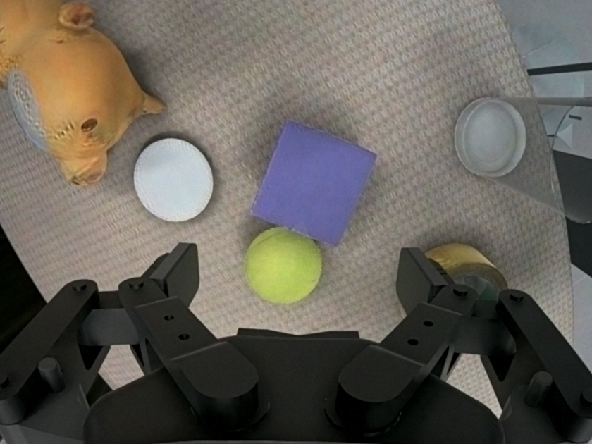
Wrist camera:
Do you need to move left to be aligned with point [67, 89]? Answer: yep
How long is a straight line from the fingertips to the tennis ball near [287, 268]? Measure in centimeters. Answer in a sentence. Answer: Measured at the fingertips, my distance to the tennis ball near [287, 268] is 12.4 cm.
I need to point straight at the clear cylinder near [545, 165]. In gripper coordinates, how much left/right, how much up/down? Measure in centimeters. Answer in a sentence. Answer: The alignment correction needed for the clear cylinder near [545, 165] in the gripper's frame is 13.9 cm right and 4.2 cm up.
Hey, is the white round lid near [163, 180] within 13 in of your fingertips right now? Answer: yep
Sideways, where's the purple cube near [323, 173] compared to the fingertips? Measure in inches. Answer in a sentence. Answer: In the left-right direction, the purple cube near [323, 173] is displaced from the claw by 0.6 in right.
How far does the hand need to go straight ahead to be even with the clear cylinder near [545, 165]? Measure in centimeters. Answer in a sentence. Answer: The forward offset of the clear cylinder near [545, 165] from the gripper's fingertips along the approach axis is 2.7 cm.
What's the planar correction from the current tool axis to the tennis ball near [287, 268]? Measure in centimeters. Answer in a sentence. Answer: To line the gripper up with the tennis ball near [287, 268] in its own frame, it should move 0.7 cm left and 5.6 cm down.
